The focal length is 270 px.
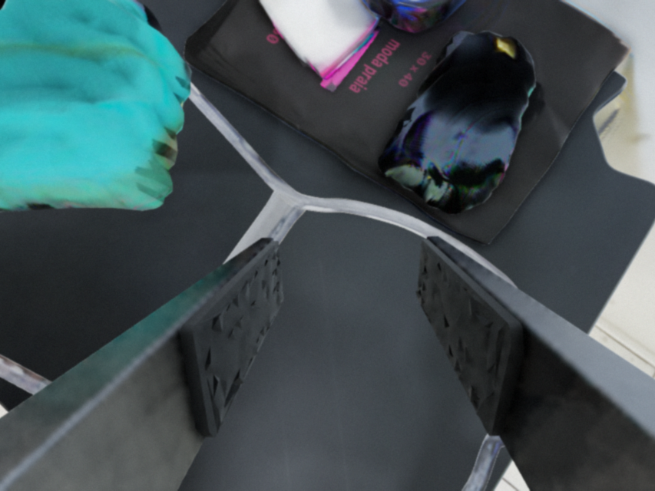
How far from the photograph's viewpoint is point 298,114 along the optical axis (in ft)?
0.98

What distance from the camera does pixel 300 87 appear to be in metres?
0.30

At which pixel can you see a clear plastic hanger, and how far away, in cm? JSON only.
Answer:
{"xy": [281, 218], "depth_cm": 28.2}

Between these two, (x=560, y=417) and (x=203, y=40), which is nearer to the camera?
(x=560, y=417)

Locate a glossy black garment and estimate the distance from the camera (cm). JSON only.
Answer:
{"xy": [452, 176], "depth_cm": 24.8}

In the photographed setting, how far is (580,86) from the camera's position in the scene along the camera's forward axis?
275 mm

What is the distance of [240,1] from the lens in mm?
327

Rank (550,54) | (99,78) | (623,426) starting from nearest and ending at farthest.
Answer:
1. (623,426)
2. (99,78)
3. (550,54)

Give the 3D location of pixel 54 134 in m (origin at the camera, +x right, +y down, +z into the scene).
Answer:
(-0.137, -0.056, 0.148)

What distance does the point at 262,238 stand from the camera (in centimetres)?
9.0

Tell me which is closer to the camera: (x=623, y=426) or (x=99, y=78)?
(x=623, y=426)

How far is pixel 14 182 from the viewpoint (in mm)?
149

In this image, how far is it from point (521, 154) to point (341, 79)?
213 mm

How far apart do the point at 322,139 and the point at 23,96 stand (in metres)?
0.21

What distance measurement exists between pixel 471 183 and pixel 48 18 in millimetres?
302

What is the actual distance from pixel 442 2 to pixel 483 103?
0.371 feet

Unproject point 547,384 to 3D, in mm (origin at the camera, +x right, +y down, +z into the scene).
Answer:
(29, 18, 33)

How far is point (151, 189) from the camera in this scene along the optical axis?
0.539 ft

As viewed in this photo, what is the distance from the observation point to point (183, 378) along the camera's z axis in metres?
0.04
